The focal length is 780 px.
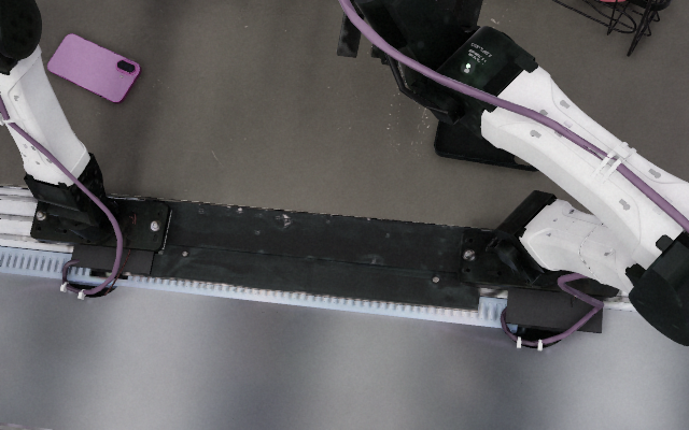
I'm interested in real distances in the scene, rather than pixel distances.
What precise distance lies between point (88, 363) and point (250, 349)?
0.23 meters

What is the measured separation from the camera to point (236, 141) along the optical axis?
1143 mm

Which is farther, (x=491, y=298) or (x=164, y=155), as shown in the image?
(x=164, y=155)

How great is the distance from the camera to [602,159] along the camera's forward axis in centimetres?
60.6

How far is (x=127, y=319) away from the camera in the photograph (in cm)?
109.0

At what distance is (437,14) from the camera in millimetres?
679

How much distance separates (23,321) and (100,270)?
0.426 feet

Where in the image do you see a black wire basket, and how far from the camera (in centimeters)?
[661, 4], 93.3 centimeters

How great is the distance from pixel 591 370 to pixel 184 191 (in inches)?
23.89

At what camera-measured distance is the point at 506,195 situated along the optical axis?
105.8 cm

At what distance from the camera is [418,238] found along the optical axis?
1.06 metres

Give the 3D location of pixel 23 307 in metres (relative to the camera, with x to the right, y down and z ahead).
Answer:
(-0.460, 0.133, 1.120)

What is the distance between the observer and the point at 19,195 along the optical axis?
1.17 m

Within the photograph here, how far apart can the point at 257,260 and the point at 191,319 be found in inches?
4.81

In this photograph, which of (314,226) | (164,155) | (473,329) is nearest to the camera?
(473,329)

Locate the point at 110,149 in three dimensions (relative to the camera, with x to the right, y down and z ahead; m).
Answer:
(-0.351, -0.098, 1.172)

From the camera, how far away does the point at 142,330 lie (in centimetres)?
108.2

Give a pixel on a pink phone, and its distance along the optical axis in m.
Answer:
(110, 80), 1.196 m

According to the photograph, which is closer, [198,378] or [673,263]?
[673,263]
